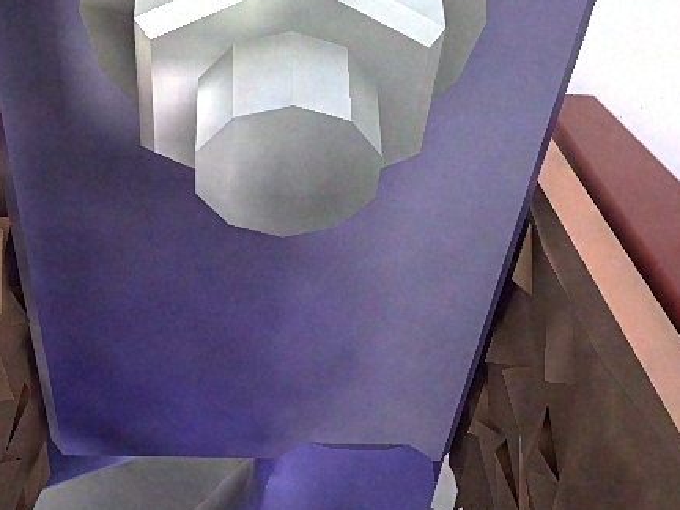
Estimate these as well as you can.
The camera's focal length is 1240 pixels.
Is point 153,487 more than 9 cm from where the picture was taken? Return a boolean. True
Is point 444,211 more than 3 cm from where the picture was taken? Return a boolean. True
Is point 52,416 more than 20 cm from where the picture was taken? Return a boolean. False
